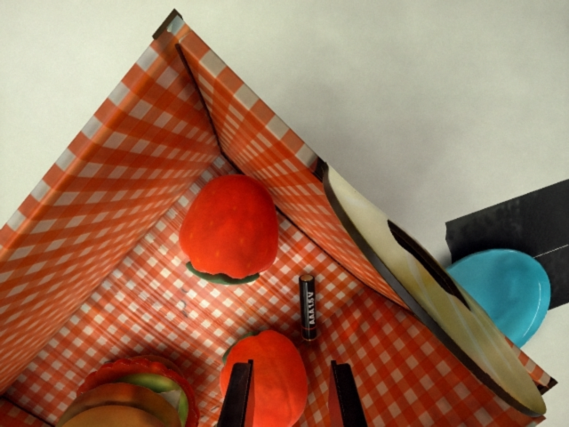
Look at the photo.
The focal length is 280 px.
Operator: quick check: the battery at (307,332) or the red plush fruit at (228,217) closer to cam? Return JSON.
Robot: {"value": "red plush fruit"}
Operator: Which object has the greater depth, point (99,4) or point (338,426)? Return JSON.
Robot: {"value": "point (99,4)"}
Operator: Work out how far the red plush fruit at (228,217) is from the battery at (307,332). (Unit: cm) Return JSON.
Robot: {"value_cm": 10.5}
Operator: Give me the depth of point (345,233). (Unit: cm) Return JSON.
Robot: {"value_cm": 10.7}
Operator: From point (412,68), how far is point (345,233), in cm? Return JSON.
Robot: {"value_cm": 12.0}
